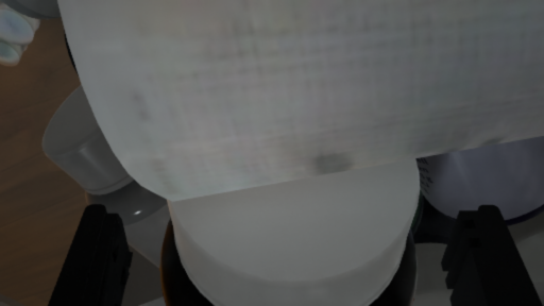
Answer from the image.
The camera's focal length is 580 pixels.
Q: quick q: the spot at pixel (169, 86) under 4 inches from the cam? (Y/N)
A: Y
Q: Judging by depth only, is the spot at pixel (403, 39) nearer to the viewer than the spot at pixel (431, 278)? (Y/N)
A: Y
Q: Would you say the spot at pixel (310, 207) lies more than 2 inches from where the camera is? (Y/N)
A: Y
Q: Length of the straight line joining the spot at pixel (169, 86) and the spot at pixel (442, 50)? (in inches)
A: 1.2 inches
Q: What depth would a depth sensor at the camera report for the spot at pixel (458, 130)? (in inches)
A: 2.8 inches
